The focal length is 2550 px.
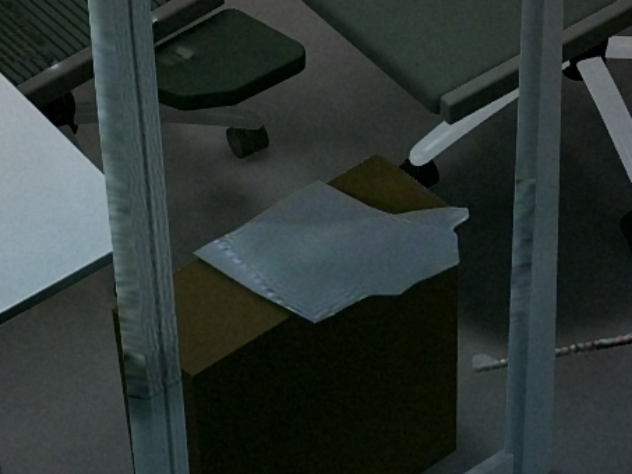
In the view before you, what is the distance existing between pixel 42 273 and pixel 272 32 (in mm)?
821

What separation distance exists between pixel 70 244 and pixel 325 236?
447mm

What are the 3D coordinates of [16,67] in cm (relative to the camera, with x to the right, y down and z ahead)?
(-38.2, -21.6, 324.7)

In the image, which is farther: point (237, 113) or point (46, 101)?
point (237, 113)

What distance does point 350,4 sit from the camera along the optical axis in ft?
10.86

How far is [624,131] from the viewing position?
11.826 feet

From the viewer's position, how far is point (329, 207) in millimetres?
3044

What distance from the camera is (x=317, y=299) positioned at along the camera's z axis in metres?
2.94

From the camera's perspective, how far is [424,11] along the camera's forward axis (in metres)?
3.29

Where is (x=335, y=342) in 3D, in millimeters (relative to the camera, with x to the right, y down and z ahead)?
(23, 125, 3026)

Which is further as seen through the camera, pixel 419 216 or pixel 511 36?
pixel 511 36

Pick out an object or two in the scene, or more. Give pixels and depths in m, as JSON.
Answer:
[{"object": "grey sheet", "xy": [318, 227], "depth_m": 3.020}]

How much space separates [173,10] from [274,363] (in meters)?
0.57

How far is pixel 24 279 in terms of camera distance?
2.62m

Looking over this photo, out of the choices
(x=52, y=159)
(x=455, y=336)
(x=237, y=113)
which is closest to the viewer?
(x=52, y=159)

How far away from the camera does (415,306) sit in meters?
3.09

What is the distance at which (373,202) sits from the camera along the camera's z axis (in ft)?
10.03

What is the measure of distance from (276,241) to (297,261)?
0.130ft
